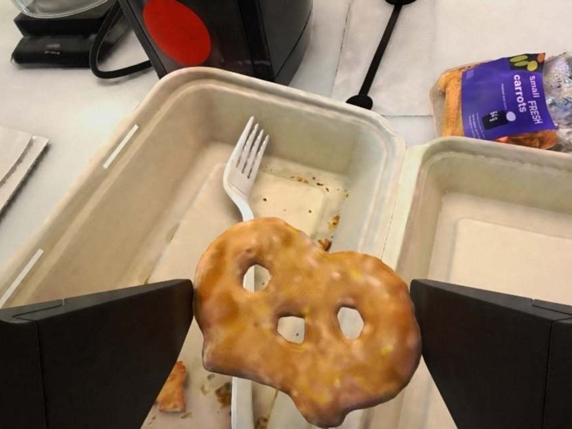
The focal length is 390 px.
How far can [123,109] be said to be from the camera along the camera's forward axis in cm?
35.9

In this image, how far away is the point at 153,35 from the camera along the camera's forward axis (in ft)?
0.925

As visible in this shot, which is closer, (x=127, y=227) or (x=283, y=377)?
(x=283, y=377)

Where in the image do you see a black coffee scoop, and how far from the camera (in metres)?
(367, 100), 0.299 metres

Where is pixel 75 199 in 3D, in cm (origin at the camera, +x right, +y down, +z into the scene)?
(-11.0, -0.8, 20.9)

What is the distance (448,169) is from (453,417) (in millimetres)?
180

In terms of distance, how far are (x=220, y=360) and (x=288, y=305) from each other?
2.1cm

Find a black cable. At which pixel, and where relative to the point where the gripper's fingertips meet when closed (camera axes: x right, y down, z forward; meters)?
(115, 5), offset (-0.171, -0.229, 0.289)

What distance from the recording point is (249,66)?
0.954ft

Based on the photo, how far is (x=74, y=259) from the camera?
0.670ft

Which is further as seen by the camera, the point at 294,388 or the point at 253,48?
the point at 253,48

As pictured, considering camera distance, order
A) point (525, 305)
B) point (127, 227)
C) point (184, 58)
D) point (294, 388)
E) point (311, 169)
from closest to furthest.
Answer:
1. point (525, 305)
2. point (294, 388)
3. point (127, 227)
4. point (311, 169)
5. point (184, 58)

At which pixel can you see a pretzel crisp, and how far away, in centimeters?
(225,314), 9.9 centimeters

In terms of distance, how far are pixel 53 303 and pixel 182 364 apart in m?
0.145

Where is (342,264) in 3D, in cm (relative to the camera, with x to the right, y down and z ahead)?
(1.4, 1.3, 9.7)

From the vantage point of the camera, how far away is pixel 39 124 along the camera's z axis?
0.368m

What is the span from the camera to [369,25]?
365 mm

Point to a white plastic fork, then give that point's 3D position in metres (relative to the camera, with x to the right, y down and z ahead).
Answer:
(235, 182), at (-0.031, -0.020, 0.241)

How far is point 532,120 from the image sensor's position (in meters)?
0.217

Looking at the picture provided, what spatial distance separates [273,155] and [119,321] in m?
0.212

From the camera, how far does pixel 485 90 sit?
23.8 cm
